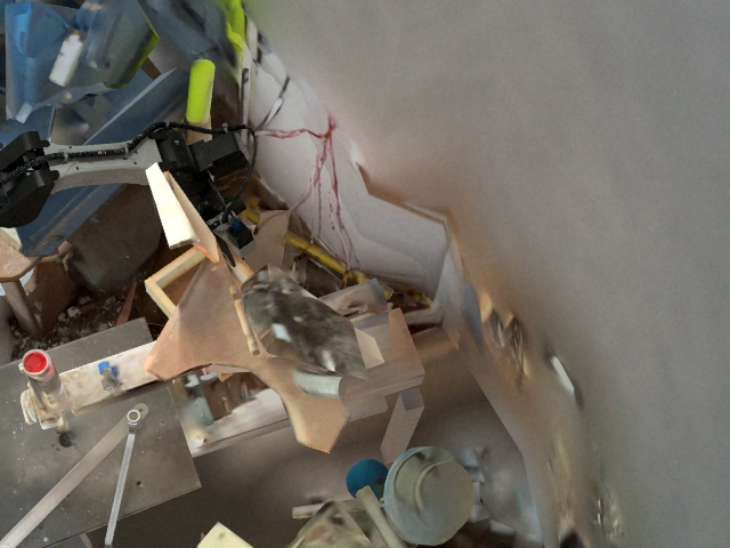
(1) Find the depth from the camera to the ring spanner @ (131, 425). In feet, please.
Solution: 7.0 ft
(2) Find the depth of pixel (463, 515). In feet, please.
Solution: 6.2 ft
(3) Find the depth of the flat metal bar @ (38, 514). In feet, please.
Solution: 6.8 ft
